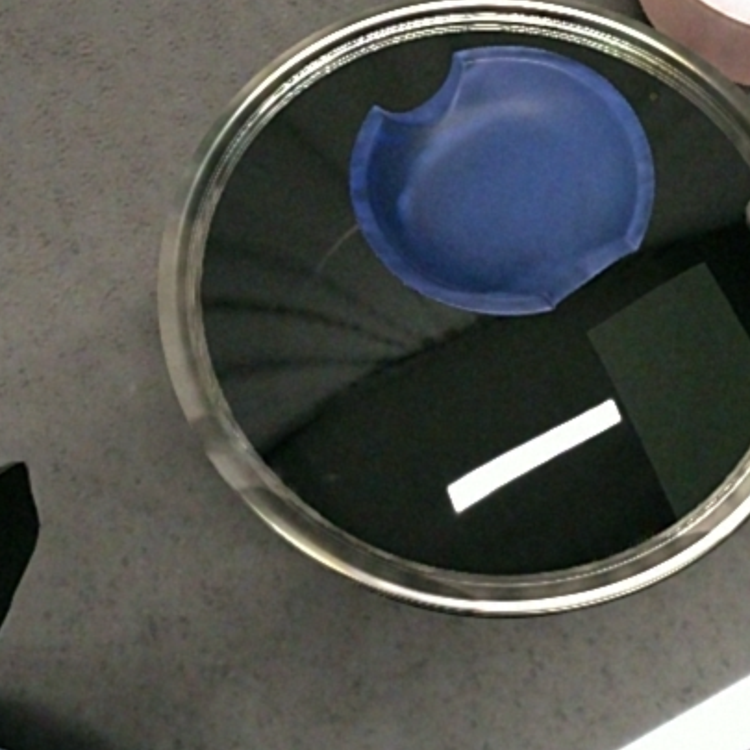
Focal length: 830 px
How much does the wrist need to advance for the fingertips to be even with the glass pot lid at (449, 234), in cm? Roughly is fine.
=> 9 cm.
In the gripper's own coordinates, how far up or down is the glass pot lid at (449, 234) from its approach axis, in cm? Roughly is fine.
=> 1 cm up.
